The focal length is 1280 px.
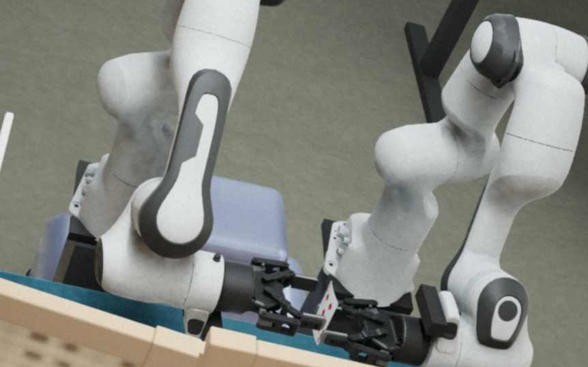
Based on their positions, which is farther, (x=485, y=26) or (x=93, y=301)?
(x=93, y=301)

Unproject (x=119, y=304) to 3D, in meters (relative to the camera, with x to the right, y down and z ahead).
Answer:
(-0.302, 0.211, 2.223)

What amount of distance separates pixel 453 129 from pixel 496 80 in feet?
0.940

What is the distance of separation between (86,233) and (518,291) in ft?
2.616

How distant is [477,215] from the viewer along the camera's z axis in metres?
2.046

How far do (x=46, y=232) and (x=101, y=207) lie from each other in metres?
0.596

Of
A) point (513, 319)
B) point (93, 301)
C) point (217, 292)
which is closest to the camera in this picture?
point (217, 292)

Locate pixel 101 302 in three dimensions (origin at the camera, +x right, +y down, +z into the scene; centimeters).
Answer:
(-33.2, 20.6, 221.2)

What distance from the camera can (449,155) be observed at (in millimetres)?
2228

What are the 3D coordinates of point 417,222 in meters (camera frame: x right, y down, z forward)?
(0.223, 0.070, 2.316)

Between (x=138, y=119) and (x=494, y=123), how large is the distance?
600 mm

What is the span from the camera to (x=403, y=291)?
246.8 centimetres

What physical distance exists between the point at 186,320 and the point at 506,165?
0.536 m

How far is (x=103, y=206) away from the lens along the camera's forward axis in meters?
2.276

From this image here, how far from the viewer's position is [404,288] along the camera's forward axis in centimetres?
246.3

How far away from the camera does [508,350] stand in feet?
6.477

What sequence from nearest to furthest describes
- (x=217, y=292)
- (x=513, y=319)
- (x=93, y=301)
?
1. (x=217, y=292)
2. (x=513, y=319)
3. (x=93, y=301)

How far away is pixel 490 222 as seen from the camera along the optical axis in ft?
6.698

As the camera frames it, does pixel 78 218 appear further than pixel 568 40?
Yes

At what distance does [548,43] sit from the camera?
1.968 m

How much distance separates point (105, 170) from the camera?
7.424 ft

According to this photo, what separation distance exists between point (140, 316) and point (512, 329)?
657 millimetres

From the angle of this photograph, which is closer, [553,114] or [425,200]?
[553,114]
